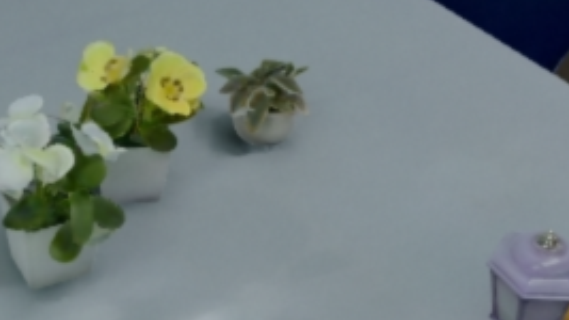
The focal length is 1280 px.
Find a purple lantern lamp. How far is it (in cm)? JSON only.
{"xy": [529, 259], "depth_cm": 92.6}
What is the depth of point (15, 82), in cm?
130.9
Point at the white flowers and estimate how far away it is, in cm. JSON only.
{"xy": [43, 218], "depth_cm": 101.9}
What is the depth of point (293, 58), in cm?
143.4
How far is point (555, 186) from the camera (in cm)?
131.5
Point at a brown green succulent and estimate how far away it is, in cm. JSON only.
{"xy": [271, 101], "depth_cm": 125.2}
